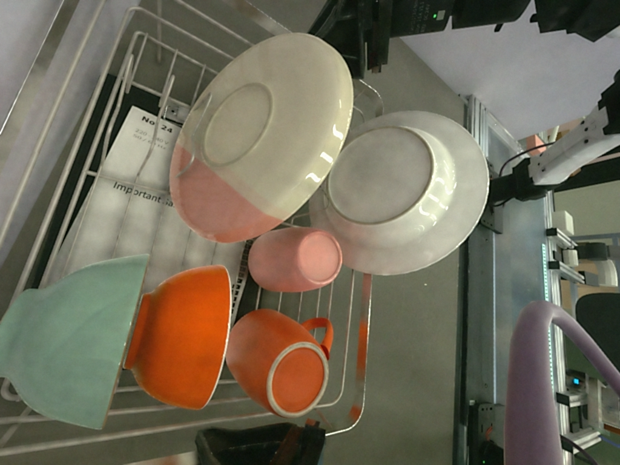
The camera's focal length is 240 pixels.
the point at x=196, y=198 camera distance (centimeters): 21.5
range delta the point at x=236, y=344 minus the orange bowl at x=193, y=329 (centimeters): 7.4
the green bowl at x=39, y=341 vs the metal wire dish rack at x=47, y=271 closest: green bowl
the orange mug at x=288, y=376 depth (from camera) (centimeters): 19.7
